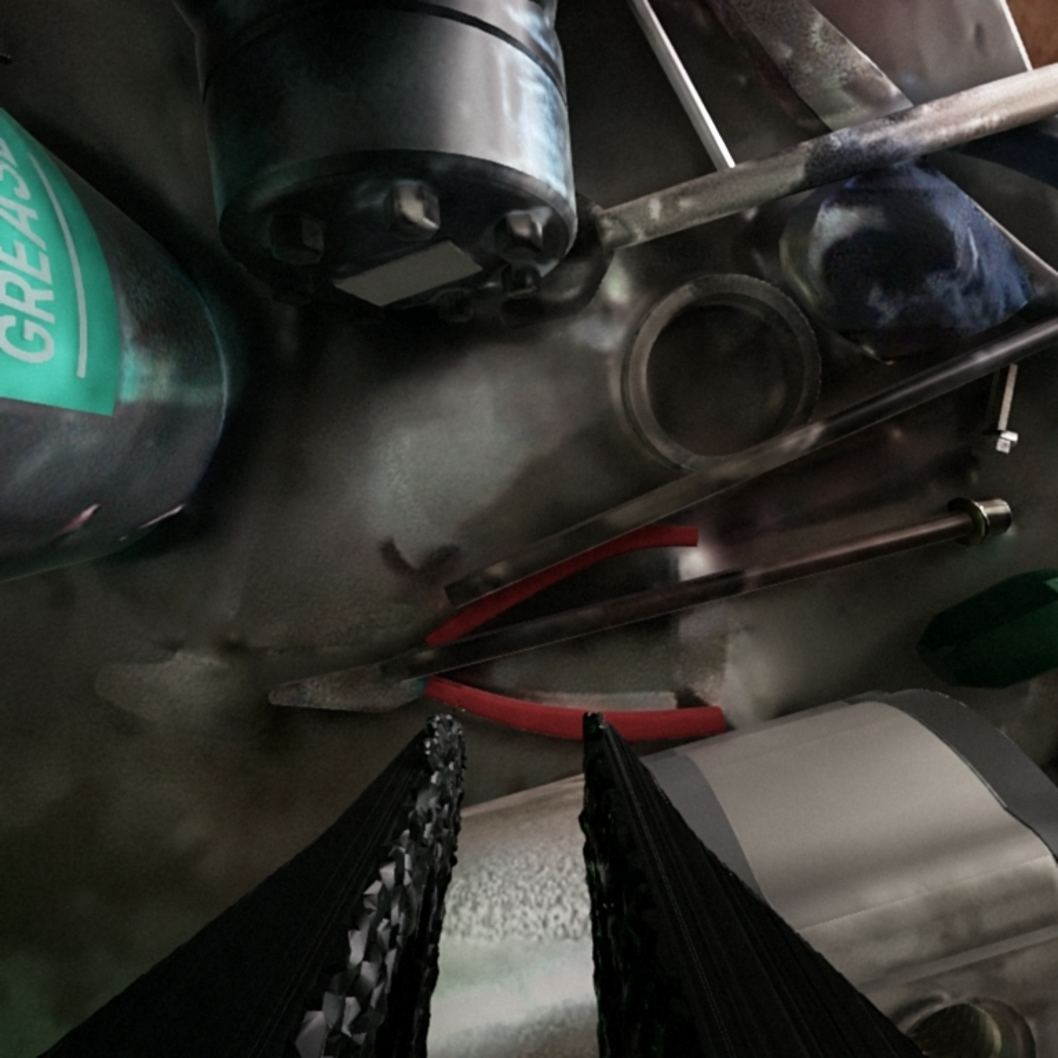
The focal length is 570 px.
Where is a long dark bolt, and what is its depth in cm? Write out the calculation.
Position in the image: (638, 606)
Edges: (396, 657), (1010, 511)
Size in the image = √((1010 − 396)² + (657 − 511)²) = 631 px
True size ≈ 20.0 cm
Distance from the camera = focal length × true size ÷ size in the image = 570 × 20.0 ÷ 631 = 18.1 cm
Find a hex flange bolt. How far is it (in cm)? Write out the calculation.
Position in the image: (1000, 401)
Edges: (992, 380), (992, 458)
Size in the image = 458 − 380 = 78 px
True size ≈ 2.6 cm
Distance from the camera = focal length × true size ÷ size in the image = 570 × 2.6 ÷ 78 = 19.0 cm
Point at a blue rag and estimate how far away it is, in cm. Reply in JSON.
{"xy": [875, 244], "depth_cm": 16.5}
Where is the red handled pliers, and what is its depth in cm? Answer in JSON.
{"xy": [376, 693], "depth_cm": 18.2}
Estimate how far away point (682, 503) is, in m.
0.171
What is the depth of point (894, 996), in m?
0.113
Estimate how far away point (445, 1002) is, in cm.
11.6
